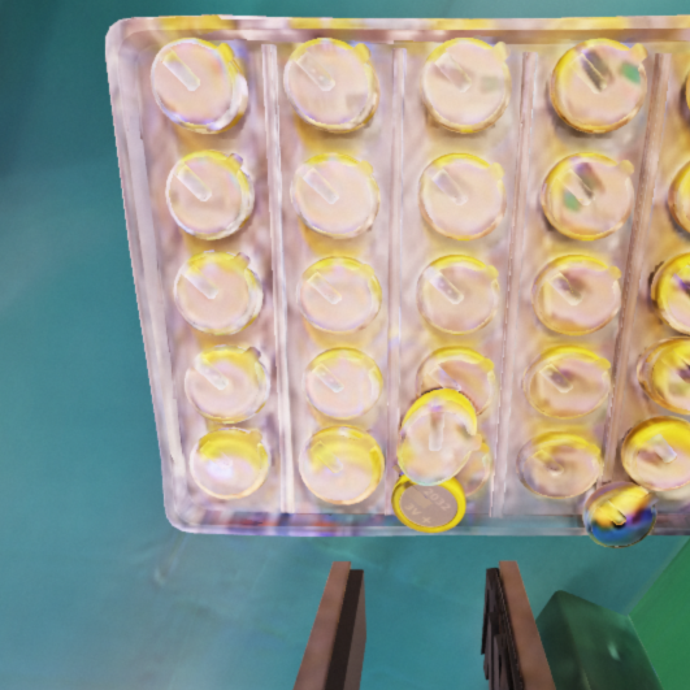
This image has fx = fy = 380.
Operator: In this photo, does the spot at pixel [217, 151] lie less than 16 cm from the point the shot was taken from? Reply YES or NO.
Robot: YES
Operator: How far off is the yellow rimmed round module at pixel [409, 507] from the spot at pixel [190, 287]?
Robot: About 8.4 cm.
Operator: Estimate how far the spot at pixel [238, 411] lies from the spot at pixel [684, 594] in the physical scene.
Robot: Roughly 24.8 cm.
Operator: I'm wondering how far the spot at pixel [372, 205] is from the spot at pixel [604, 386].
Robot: I get 7.8 cm.
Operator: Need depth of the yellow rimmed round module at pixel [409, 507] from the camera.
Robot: Around 11.7 cm.
